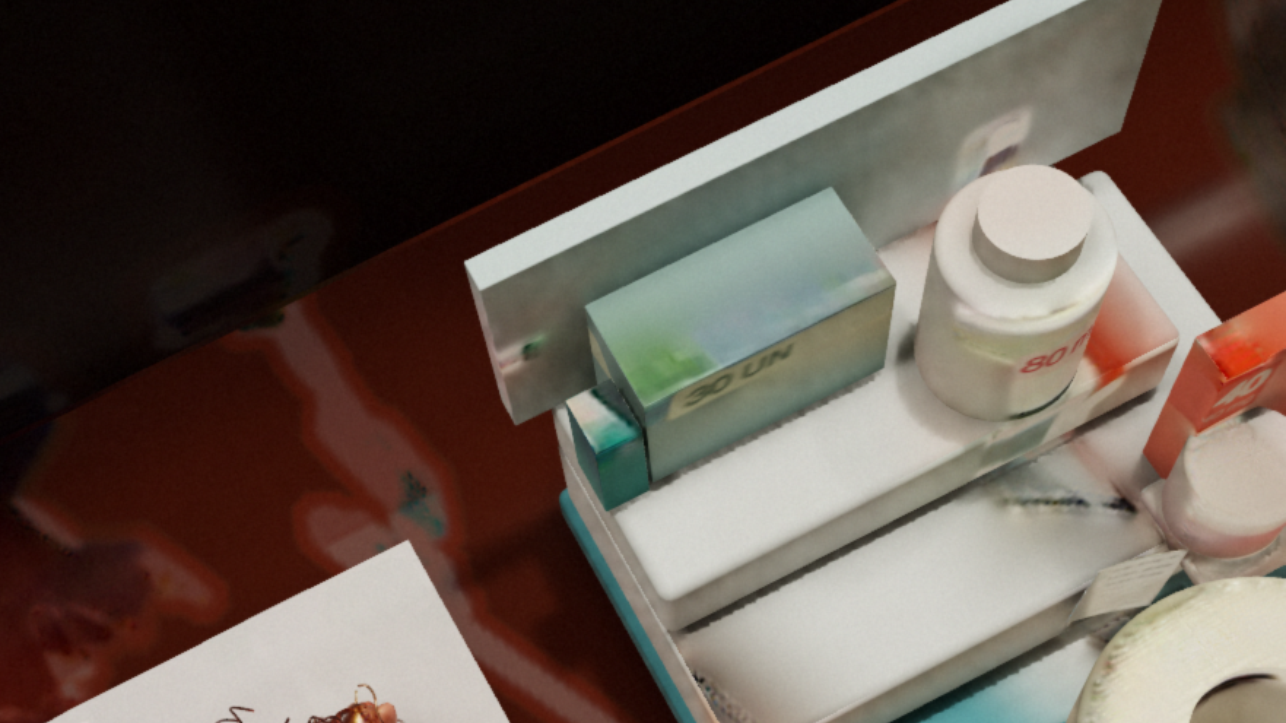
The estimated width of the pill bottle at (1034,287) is 5.6 centimetres.
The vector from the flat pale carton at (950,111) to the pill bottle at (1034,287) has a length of 7.4 centimetres.
